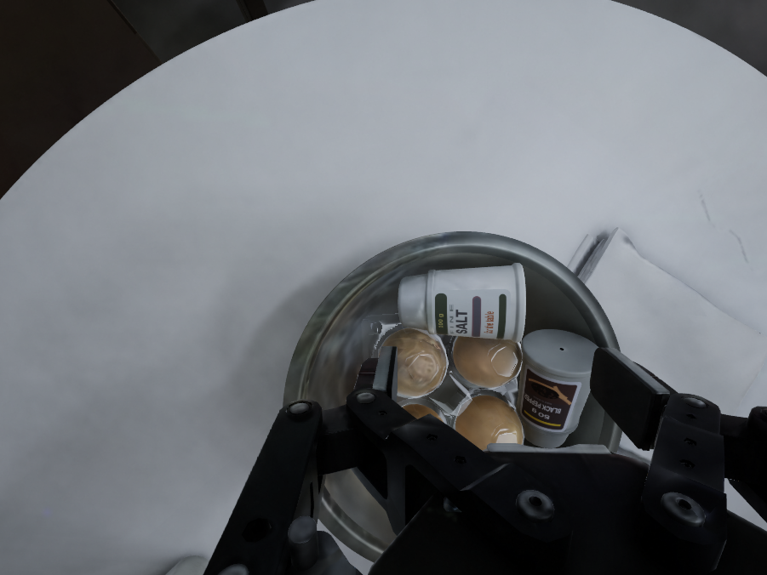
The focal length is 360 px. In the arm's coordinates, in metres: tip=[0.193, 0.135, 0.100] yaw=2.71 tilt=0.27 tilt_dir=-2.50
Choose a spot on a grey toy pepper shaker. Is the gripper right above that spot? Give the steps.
Grey toy pepper shaker: pixel (568, 379)
Going straight down, the gripper lands at: (449, 334)
Error right in the picture ≈ 0.053 m
Error up in the picture ≈ -0.019 m
Picture right, in the arm's axes = (cos(yaw), sin(yaw)) = (cos(2.71), sin(2.71)) = (-0.908, 0.418)
Picture up, in the arm's axes = (-sin(yaw), cos(yaw)) = (-0.418, -0.908)
Move = error right * picture right + error up * picture up = 0.053 * (-0.908, 0.418) + (-0.019) * (-0.418, -0.908) = (-0.040, 0.039) m
New position = tip + move = (0.193, 0.135) + (-0.040, 0.039) = (0.153, 0.174) m
Length of the move = sqrt((-0.040)^2 + 0.039^2) = 0.056 m
Lined up (within 0.02 m)? 0.056 >= 0.02, so no
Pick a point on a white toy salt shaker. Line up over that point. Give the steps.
White toy salt shaker: pixel (499, 299)
Going straight down, the gripper lands at: (449, 334)
Error right in the picture ≈ 0.014 m
Error up in the picture ≈ 0.024 m
Picture right, in the arm's axes = (cos(yaw), sin(yaw)) = (cos(2.71), sin(2.71)) = (-0.908, 0.418)
Picture up, in the arm's axes = (-sin(yaw), cos(yaw)) = (-0.418, -0.908)
Move = error right * picture right + error up * picture up = 0.014 * (-0.908, 0.418) + 0.024 * (-0.418, -0.908) = (-0.023, -0.016) m
New position = tip + move = (0.193, 0.135) + (-0.023, -0.016) = (0.170, 0.119) m
Length of the move = sqrt((-0.023)^2 + (-0.016)^2) = 0.028 m
Already lined up (within 0.02 m)? 0.028 >= 0.02, so no
